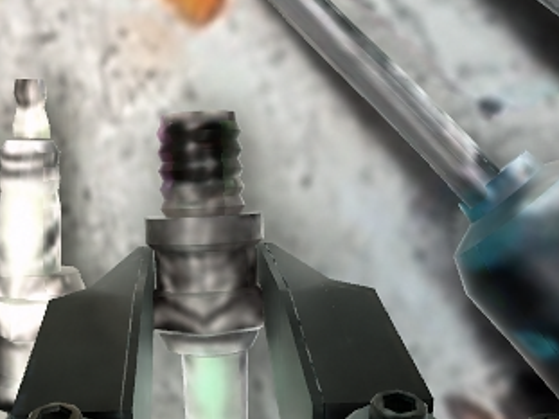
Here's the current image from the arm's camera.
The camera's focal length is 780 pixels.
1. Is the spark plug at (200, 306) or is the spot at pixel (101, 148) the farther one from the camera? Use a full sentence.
Between the spark plug at (200, 306) and the spot at pixel (101, 148), the more distant from the lens is the spot at pixel (101, 148).
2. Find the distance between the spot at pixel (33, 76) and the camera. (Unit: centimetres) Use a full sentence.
The estimated depth of the spot at pixel (33, 76) from the camera is 14.6 cm.
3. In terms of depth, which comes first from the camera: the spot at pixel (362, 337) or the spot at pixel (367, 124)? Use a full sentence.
Between the spot at pixel (362, 337) and the spot at pixel (367, 124), the one closer to the camera is the spot at pixel (362, 337).
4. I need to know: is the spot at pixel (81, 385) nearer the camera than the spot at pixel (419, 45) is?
yes
